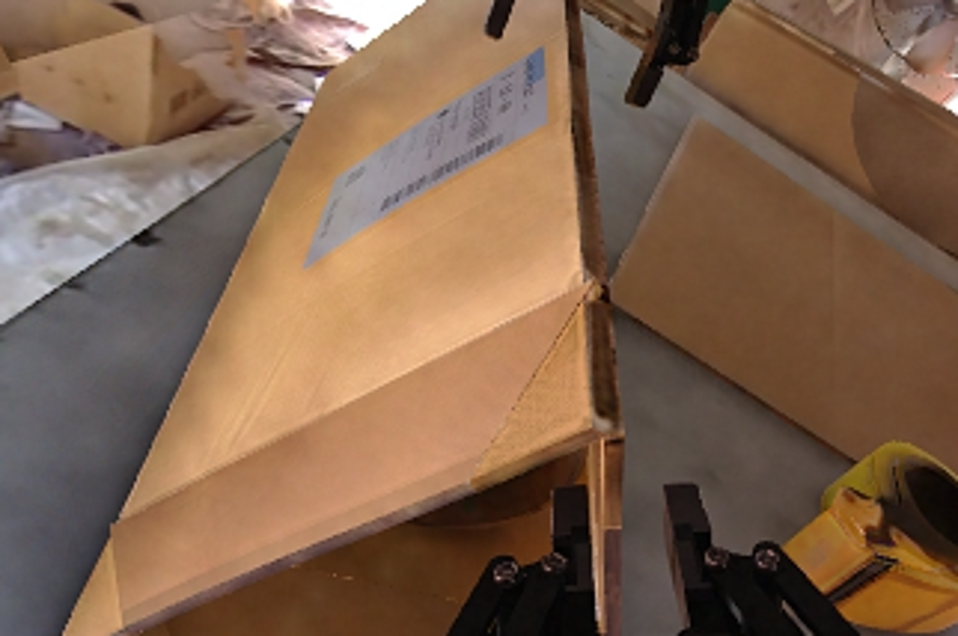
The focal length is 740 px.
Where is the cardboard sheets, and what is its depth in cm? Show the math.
Location: (902, 147)
Edges: (889, 208), (948, 110)
Size in the image = √((948 - 889)² + (208 - 110)²) = 114 px
Real size ≈ 15.7 cm
Depth = focal length · real size / size in the image = 740 · 15.7 / 114 = 101.9 cm
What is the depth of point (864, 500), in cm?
44.8
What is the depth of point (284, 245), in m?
0.367
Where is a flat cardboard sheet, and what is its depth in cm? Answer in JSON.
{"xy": [846, 319], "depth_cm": 74.9}
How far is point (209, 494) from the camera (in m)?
0.251
